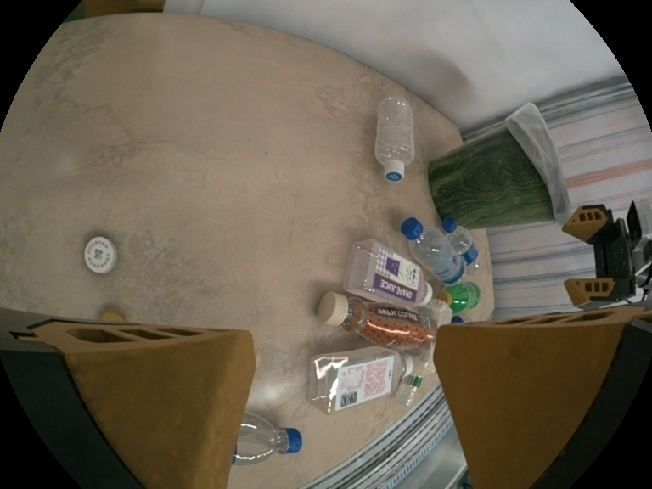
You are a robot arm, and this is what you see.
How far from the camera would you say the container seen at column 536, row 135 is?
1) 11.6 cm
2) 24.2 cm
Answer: 2)
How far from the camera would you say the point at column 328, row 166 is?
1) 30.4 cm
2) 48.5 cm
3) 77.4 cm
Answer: 1)
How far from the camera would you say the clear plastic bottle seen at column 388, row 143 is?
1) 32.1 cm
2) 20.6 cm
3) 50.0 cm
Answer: 1)
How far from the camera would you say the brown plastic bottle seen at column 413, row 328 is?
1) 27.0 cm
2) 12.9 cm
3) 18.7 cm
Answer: 1)
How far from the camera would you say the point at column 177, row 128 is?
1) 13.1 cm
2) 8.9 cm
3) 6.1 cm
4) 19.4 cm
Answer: 4)
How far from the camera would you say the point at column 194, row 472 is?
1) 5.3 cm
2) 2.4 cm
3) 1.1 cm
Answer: 2)
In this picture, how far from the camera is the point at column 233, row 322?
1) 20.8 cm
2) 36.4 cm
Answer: 1)
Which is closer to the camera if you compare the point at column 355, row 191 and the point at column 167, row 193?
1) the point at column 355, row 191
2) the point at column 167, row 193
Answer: 2)
